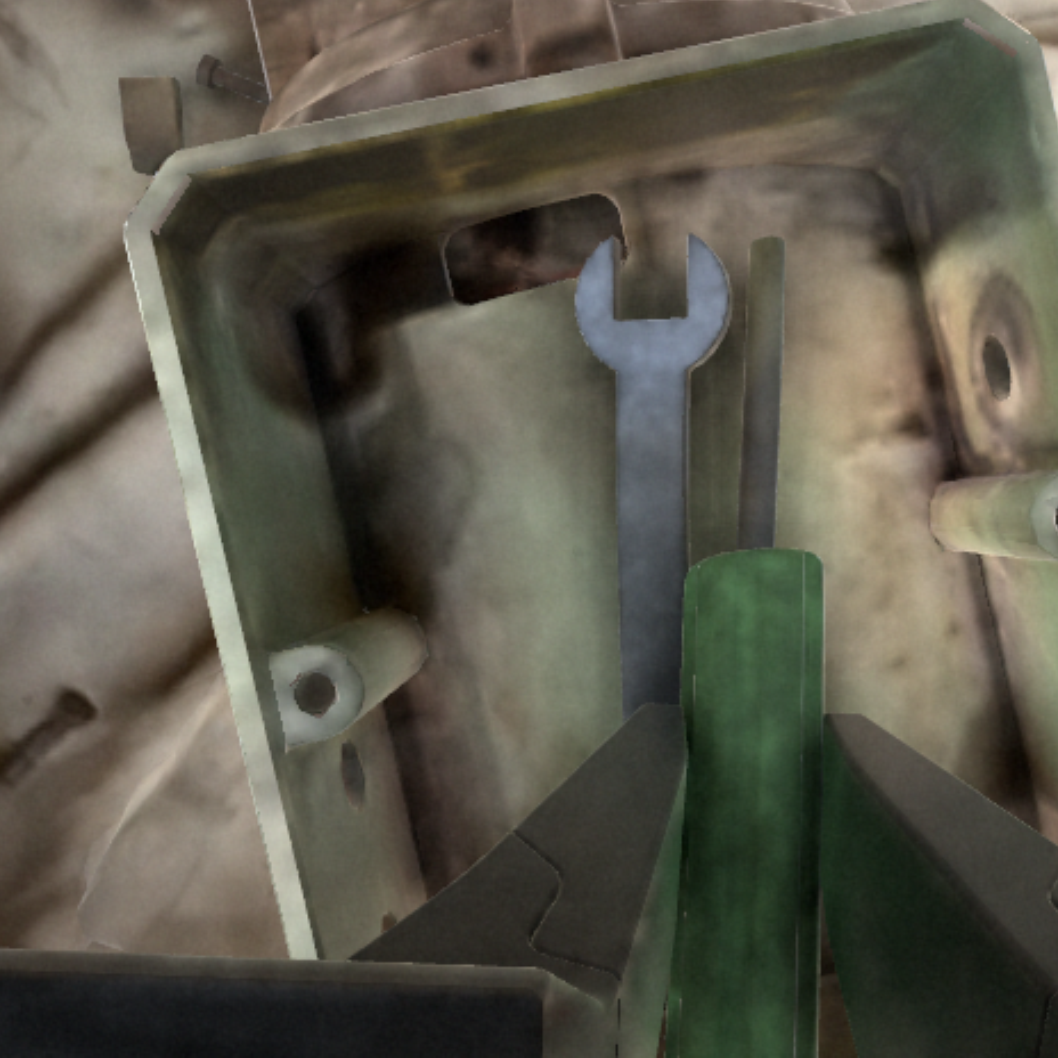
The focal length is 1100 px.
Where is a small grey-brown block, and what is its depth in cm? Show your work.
Pixel: (147, 101)
Endpoints: (123, 127), (182, 123)
Size in pixels = √((182 - 123)² + (127 - 123)²) = 59 px
Actual size ≈ 1.4 cm
Depth = focal length × actual size / size in pixels = 1100 × 1.4 / 59 = 26.1 cm
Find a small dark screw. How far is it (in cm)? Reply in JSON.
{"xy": [208, 78], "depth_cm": 25.8}
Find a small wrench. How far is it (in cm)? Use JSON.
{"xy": [653, 379], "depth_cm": 12.0}
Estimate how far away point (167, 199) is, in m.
0.102
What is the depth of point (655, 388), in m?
0.120
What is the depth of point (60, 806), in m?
0.278
